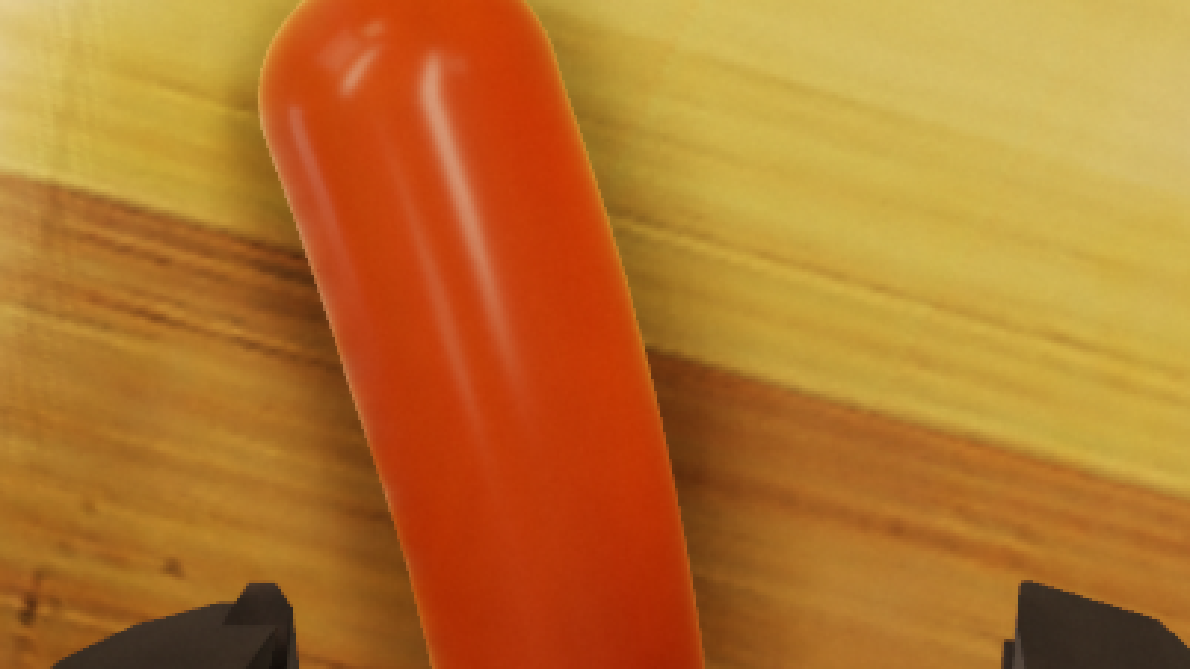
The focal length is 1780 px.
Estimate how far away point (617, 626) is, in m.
0.17
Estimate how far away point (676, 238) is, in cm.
18.1
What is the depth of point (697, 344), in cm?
18.6
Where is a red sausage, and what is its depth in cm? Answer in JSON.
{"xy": [418, 261], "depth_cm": 15.4}
